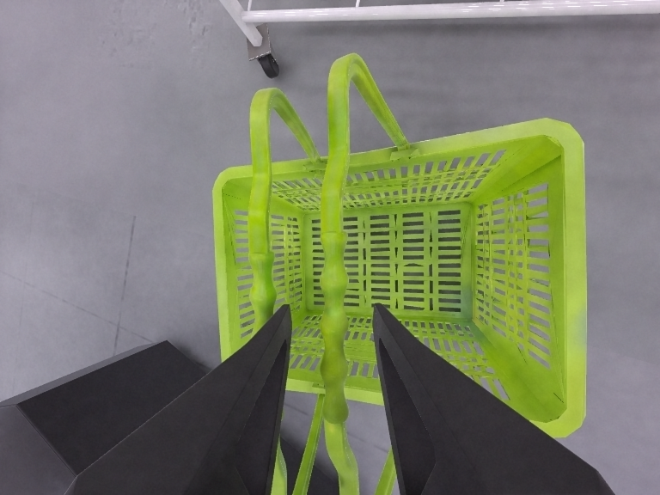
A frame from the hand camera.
The estimated depth of the white wire rack @ (x=266, y=53) from the camera is 40cm.
Measured from the camera, the green basket @ (x=549, y=144) is 20cm away.
The distance separating the green basket @ (x=549, y=144) and the white wire rack @ (x=266, y=53) is roughly 42cm.
